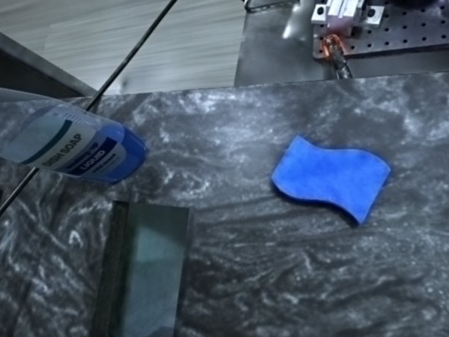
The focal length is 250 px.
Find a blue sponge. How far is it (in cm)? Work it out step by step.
Location: (350, 176)
Endpoints: (282, 157), (377, 193)
Span in the image = sqrt((377 - 282)^2 + (193 - 157)^2) = 102 px
Real span ≈ 10.7 cm
Distance = focal length * real span / span in the image = 250 * 10.7 / 102 = 26.2 cm
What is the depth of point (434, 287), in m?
0.249
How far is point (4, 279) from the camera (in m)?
0.437
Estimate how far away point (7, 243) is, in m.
0.451
